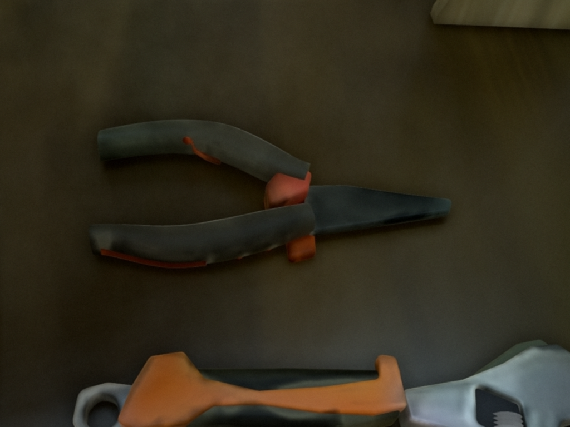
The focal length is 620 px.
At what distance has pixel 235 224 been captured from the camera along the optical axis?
0.262 metres

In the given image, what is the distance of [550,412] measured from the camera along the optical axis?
0.231 metres

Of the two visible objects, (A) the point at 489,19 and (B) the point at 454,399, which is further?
(A) the point at 489,19

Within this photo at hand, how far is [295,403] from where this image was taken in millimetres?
218

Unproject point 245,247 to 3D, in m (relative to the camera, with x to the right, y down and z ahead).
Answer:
(-0.017, 0.014, 0.262)

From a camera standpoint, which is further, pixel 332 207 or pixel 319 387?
pixel 332 207

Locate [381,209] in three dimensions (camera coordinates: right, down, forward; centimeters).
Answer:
(4.4, -0.2, 28.7)

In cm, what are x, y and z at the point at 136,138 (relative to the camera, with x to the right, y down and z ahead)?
(-6.8, -3.5, 28.6)

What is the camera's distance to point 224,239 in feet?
0.844

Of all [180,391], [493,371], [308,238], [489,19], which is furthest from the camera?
[489,19]

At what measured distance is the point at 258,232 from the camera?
0.857 ft

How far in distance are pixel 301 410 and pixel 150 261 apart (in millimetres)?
89

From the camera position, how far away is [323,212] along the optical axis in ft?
0.924

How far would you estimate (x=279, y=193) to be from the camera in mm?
278

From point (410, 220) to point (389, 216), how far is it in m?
0.011

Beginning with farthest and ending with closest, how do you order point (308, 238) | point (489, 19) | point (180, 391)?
point (489, 19) > point (308, 238) > point (180, 391)

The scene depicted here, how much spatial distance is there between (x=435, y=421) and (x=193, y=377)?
8.8cm

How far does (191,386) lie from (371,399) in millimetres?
64

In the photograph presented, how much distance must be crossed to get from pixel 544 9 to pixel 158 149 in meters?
0.260

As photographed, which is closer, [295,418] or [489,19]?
[295,418]

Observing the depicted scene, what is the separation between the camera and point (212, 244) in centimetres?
25.6

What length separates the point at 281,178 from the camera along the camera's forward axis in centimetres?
28.3
